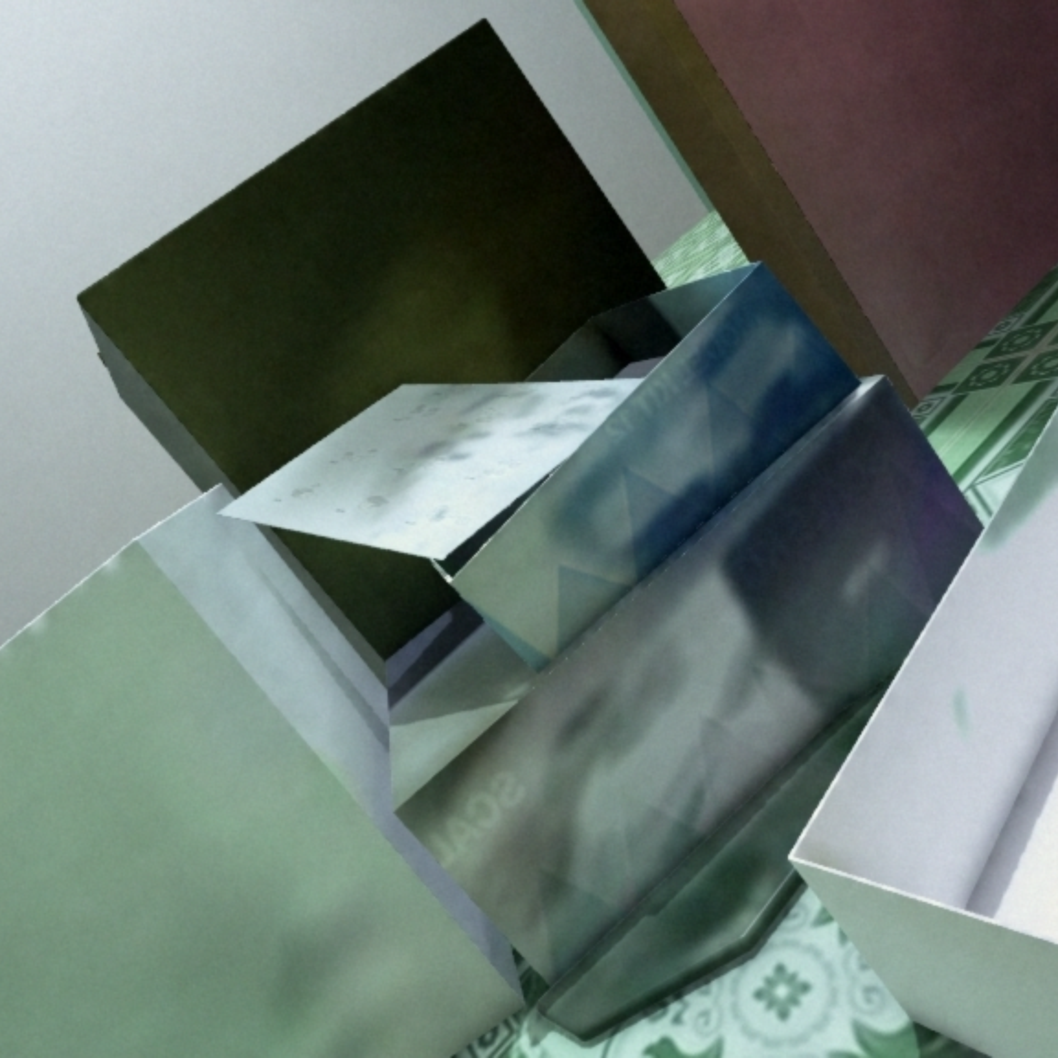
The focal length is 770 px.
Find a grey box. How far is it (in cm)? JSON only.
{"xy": [487, 750], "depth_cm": 33.8}
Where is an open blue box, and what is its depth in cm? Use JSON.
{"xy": [686, 428], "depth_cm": 35.8}
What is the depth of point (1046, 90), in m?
0.617
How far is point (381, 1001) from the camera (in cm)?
35.3
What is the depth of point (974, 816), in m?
0.273
